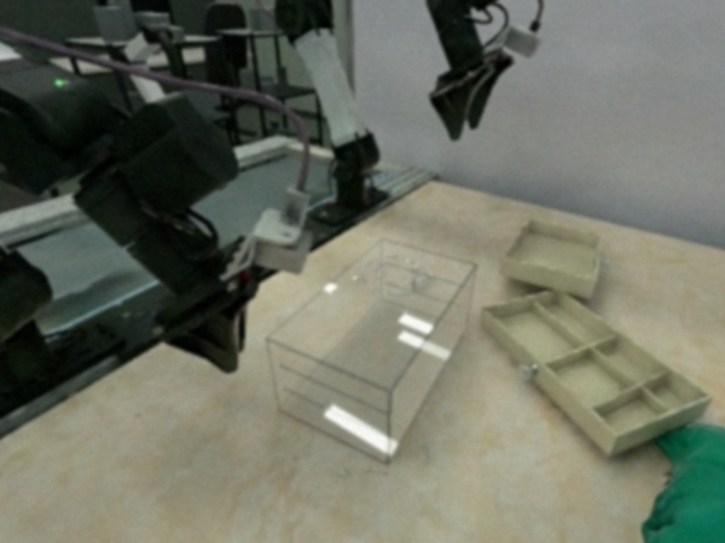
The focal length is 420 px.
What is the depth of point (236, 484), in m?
0.385
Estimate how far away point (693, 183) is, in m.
0.812
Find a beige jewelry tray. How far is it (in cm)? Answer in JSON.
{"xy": [645, 393], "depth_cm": 44.7}
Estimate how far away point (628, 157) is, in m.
0.854
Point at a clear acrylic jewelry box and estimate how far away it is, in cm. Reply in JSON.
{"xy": [343, 383], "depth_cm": 37.2}
